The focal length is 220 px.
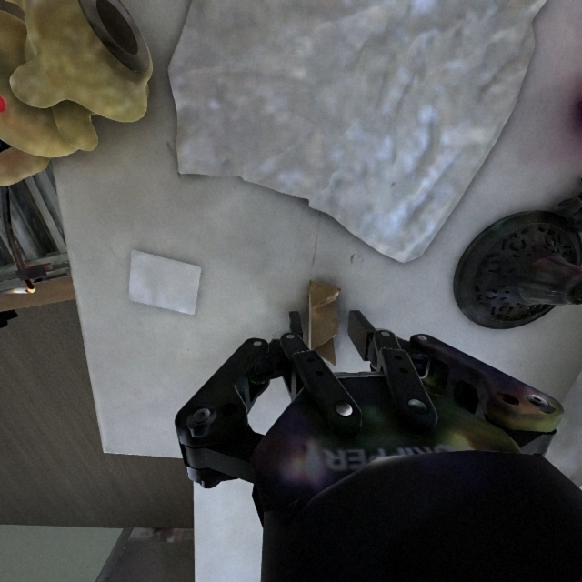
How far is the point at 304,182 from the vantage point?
147 millimetres

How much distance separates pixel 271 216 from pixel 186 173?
60 millimetres

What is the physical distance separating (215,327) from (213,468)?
0.119 m

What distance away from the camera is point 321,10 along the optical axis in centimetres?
11.8

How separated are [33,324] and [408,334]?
199.6 centimetres

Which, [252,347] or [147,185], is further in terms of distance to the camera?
[147,185]

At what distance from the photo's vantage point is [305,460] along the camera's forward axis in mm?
62

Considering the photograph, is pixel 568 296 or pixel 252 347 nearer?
pixel 252 347

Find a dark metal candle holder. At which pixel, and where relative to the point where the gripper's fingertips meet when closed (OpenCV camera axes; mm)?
(533, 285), offset (136, -27, -26)

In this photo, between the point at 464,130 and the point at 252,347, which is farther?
the point at 464,130

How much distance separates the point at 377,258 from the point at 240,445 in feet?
0.484

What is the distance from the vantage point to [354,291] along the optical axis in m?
0.176

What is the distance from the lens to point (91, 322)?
18.1cm

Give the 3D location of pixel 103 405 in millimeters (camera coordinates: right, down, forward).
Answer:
(-175, 106, 206)

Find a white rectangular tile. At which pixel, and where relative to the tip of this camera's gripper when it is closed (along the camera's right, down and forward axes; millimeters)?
(179, 289), offset (-111, -25, -3)

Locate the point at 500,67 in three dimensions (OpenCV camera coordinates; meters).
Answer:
(0.125, -0.133, 0.131)

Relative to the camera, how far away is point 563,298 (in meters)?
0.137

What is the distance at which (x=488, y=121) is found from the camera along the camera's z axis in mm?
136

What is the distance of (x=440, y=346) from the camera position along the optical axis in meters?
0.114
